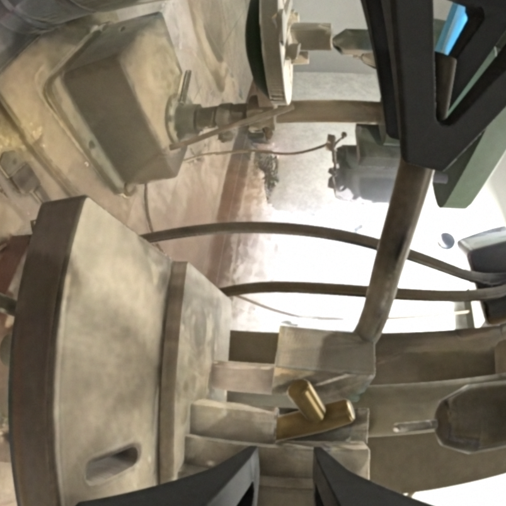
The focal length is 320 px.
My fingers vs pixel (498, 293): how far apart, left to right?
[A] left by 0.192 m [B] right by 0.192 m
B
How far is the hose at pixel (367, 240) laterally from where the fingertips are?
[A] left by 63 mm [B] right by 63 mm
B
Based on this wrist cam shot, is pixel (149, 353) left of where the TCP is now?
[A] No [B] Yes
B
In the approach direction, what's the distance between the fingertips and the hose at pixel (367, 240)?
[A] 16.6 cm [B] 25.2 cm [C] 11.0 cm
A
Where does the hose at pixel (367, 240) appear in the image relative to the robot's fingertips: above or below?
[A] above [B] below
A
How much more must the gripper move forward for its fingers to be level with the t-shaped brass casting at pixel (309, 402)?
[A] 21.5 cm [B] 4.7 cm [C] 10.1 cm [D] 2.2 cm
D
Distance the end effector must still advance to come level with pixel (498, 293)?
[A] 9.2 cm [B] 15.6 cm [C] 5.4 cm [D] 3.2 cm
B
